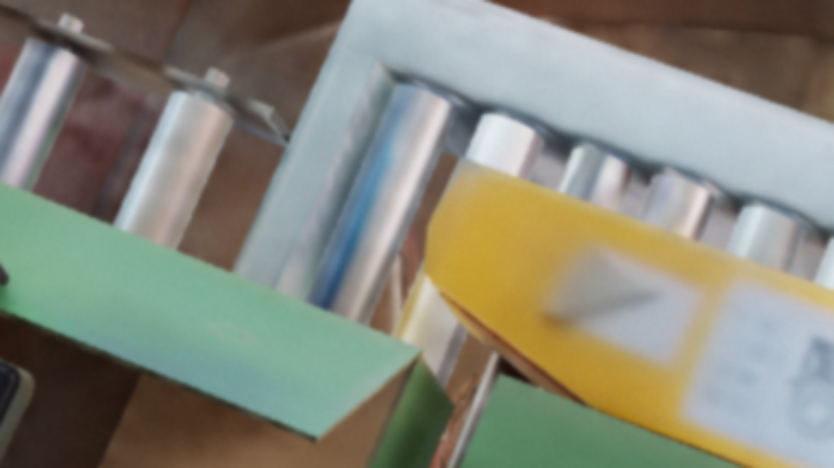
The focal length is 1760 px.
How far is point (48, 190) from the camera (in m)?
1.413
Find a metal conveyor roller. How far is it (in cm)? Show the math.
Pixel: (425, 122)
Edges: (350, 189), (413, 216)
Apparent span = sqrt((413 - 350)**2 + (216 - 189)**2) = 69 px
True span ~ 2.8 cm
Depth = focal length * true span / apparent span = 1760 * 2.8 / 69 = 71.4 cm
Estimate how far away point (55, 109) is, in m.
0.743
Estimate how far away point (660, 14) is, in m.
1.472
